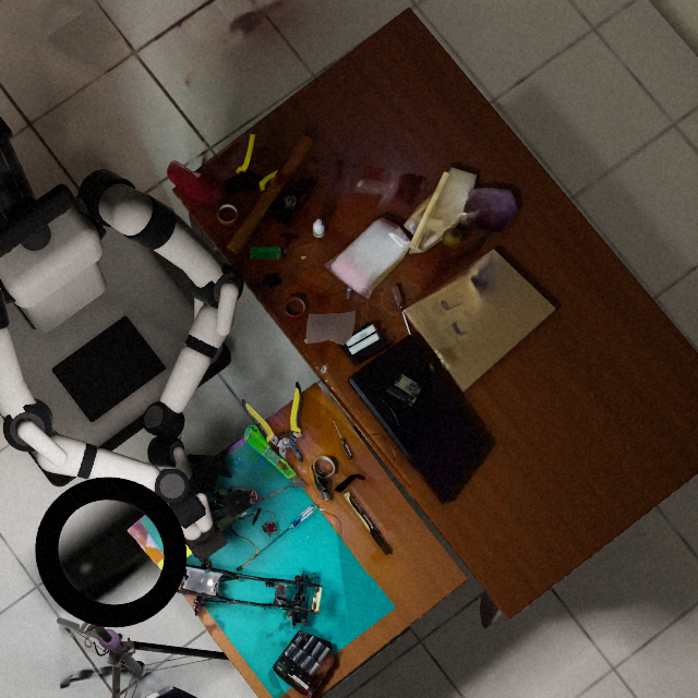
Input: Please give distance of the beige rectangular slab at (x=491, y=327) from the dark rectangular slab at (x=419, y=434). [metres] Just the number.
Output: 0.27
Input: How far is the black tripod at (x=112, y=638) to the spot at pixel (x=107, y=454) (metres)? Just the number.
Output: 0.37
Input: Let me check the distance from the spot at pixel (x=13, y=328) to the spot at pixel (x=477, y=213). [metres] Just the number.
Output: 1.04
Input: Range to the beige rectangular slab at (x=491, y=327) (metres)? Just the number.
Output: 4.20
Input: Based on this photo, what's the distance between the spot at pixel (x=172, y=558) and the spot at pixel (x=495, y=352) (metres)? Just the number.
Output: 1.10
